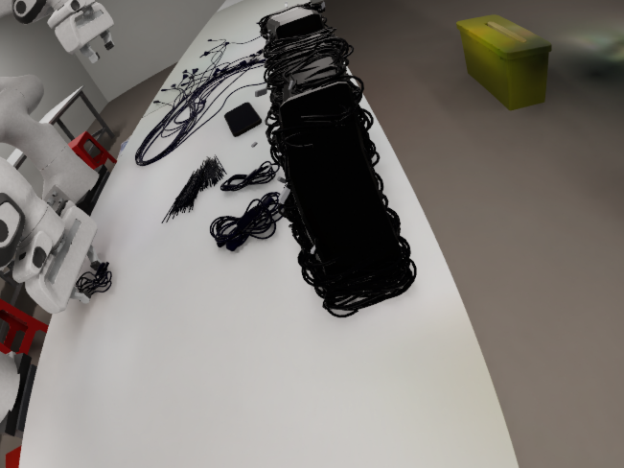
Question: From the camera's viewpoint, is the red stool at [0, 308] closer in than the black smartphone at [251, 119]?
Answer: No

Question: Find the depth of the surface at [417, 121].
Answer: Around 1806 mm

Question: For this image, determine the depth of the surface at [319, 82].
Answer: Around 365 mm

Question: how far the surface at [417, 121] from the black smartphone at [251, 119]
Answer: Around 1316 mm

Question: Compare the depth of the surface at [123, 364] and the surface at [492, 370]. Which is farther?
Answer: The surface at [492, 370]

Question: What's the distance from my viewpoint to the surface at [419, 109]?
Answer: Around 1872 mm

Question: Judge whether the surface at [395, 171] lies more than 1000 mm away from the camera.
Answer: No

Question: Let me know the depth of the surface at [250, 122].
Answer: Around 745 mm

